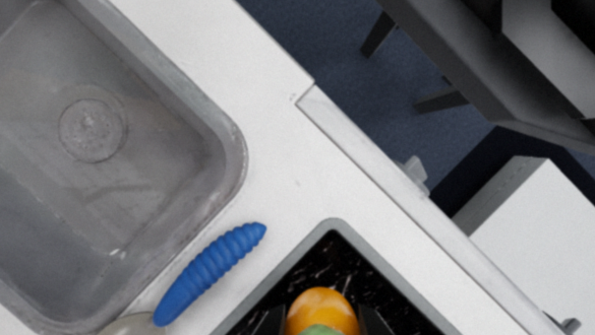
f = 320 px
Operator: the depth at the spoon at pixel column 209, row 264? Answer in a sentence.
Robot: The spoon at pixel column 209, row 264 sits 7.7 inches from the camera.
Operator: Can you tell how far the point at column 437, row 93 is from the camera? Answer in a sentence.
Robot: The point at column 437, row 93 sits 32.4 inches from the camera.
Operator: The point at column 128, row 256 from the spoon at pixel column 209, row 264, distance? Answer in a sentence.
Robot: The spoon at pixel column 209, row 264 lies at a distance from the point at column 128, row 256 of about 3.7 inches.
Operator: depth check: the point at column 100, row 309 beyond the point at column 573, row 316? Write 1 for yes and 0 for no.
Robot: 0
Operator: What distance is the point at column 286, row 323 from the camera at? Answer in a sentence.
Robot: Looking through the camera, the point at column 286, row 323 is about 6.3 inches away.
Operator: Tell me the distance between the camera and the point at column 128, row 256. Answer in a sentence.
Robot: Relative to the camera, the point at column 128, row 256 sits at a depth of 9.8 inches.
